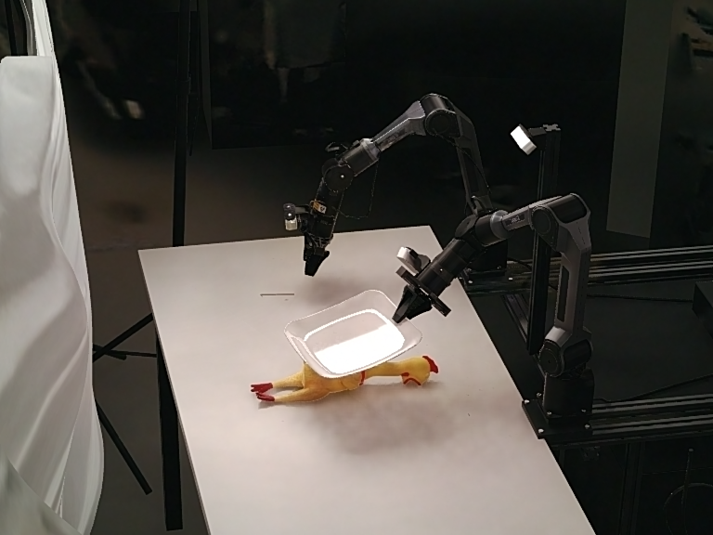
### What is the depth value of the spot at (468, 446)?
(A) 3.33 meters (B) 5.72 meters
A

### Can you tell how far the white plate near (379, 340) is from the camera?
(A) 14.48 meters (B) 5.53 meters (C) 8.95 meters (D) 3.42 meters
D

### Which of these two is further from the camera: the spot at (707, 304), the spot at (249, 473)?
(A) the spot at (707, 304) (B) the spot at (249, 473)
A

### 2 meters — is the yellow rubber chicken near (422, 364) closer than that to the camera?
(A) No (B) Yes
A

